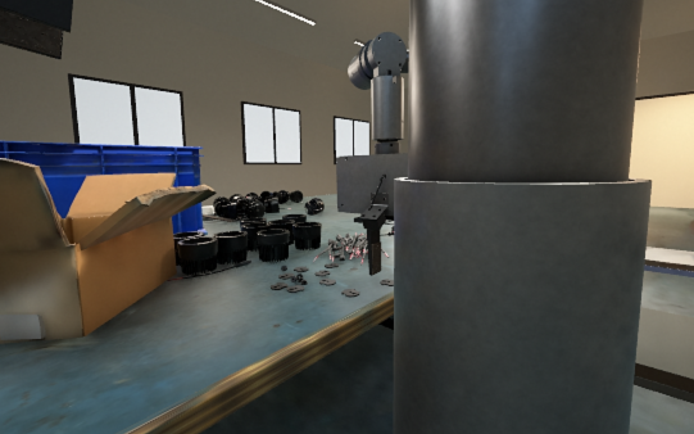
(1) Which is further off, the open cardboard box at x=1, y=274 or the black cup housing at x=205, y=251?
A. the black cup housing B. the open cardboard box
Solution: A. the black cup housing
(2) Depth to the spot at pixel x=570, y=188, please.
A. 8.5 cm B. 4.7 cm C. 15.3 cm
Solution: C. 15.3 cm
(3) I want the one farther from the camera, the spot at pixel x=18, y=402 or the spot at pixel x=373, y=69.
A. the spot at pixel x=18, y=402 B. the spot at pixel x=373, y=69
Solution: B. the spot at pixel x=373, y=69
